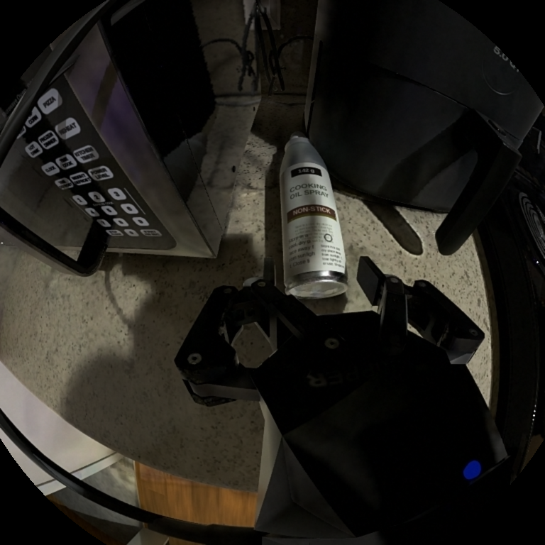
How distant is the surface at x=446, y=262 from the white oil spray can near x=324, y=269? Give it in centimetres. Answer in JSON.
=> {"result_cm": 18}
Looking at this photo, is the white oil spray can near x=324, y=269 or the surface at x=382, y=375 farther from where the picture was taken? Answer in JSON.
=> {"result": "white oil spray can near x=324, y=269"}
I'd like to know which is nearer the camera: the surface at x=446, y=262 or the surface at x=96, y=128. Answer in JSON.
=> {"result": "surface at x=96, y=128"}
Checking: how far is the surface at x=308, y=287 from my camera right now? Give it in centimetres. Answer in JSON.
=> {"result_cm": 19}
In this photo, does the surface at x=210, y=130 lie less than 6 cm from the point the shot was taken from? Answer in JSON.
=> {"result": false}
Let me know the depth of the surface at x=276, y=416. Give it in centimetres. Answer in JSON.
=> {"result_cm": 6}
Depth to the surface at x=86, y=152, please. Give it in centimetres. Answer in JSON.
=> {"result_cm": 7}
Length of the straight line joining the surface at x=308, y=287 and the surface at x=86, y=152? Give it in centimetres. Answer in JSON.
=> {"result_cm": 18}
